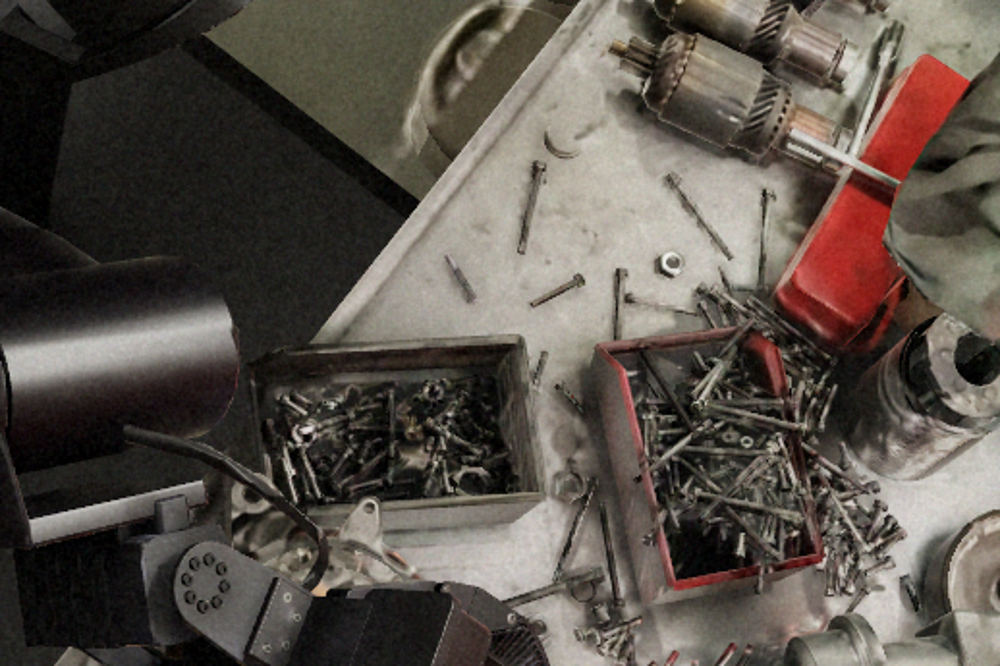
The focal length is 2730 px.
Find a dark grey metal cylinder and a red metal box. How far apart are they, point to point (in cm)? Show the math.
Dark grey metal cylinder: at (898, 417), depth ≈ 160.6 cm
Red metal box: at (854, 222), depth ≈ 168.2 cm
Difference across the image ≈ 11.7 cm
Depth difference = 168.2 - 160.6 = 7.6 cm
Straight-line distance = √(difference across the image² + depth difference²) = √(11.7² + 7.6²) = 14.0 cm
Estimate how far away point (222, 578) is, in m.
1.059
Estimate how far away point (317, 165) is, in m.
2.326
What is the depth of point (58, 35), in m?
1.033
